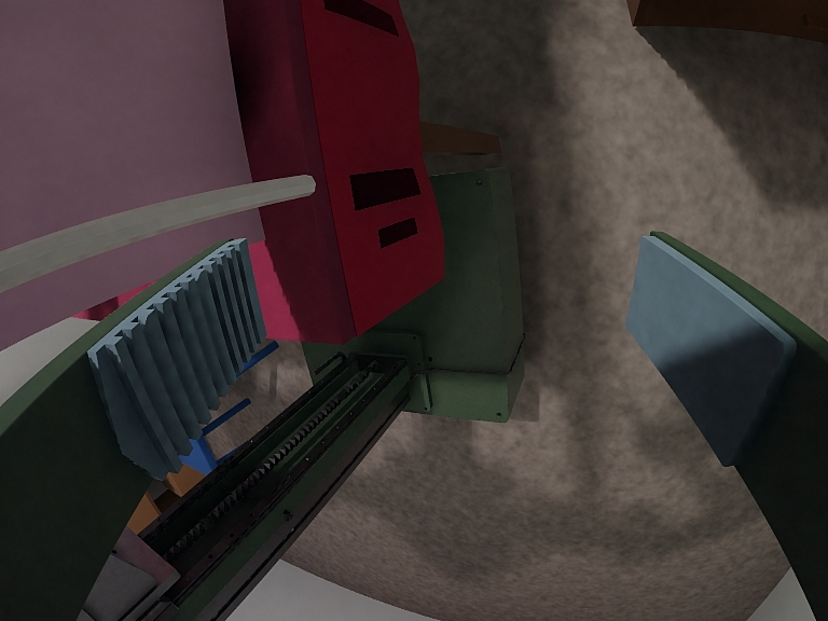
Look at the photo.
image from the wrist: is it up or down to get on point (306, 102)

up

Which ways, and how much each, should the gripper shift so its fingertips land on point (349, 11)? Measure in cm.

left by 6.1 cm / up by 11.9 cm / forward by 21.3 cm

How far to the left or right of where the gripper is pointing is point (33, 92)? Measure in cm.

left by 17.3 cm

How far laterally do the gripper fingers have to travel to be aligned with point (306, 102)? Measure in cm.

left by 7.4 cm

Give the along-axis distance from the fingertip plane to point (306, 102). Measure in cm.

15.1 cm

How much approach distance remains between the fingertips and point (33, 92)? Measure in cm.

4.4 cm

